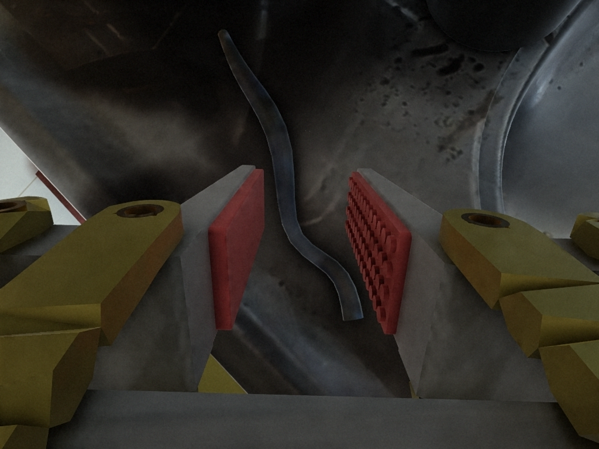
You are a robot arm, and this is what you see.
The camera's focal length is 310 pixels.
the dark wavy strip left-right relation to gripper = Right
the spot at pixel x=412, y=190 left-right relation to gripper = Right
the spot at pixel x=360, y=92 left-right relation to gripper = Right
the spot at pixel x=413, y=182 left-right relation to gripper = Right
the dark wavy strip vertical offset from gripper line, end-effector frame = Down by 3.9 cm
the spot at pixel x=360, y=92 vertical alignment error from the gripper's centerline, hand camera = Up by 3.8 cm
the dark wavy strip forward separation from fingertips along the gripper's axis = 2.7 cm
